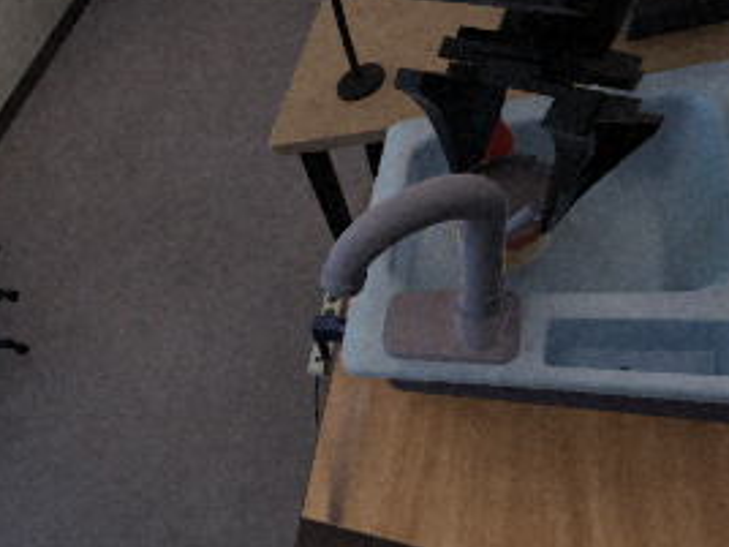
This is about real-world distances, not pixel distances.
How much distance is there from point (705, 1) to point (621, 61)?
412 millimetres

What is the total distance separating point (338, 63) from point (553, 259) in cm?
52.5

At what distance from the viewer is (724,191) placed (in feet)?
1.228

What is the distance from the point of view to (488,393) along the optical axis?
14.68 inches

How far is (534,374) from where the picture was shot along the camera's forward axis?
313 mm

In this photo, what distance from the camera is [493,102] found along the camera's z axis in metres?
0.362

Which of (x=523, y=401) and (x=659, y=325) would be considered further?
(x=523, y=401)

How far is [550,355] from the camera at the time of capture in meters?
0.358

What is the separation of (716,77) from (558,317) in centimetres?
22.1

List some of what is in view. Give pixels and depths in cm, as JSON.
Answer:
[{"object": "gray faucet spout", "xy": [346, 276], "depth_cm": 21.1}]

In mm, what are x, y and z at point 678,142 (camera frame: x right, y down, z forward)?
(227, -87, 450)

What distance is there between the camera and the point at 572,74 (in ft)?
0.837

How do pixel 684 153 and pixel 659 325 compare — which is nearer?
pixel 659 325

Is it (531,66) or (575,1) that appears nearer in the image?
(575,1)

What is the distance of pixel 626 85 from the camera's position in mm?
317

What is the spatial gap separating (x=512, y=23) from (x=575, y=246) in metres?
0.204

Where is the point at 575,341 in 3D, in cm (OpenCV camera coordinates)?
(13.6, 5.7, 35.4)

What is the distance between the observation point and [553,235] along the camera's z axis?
1.461ft
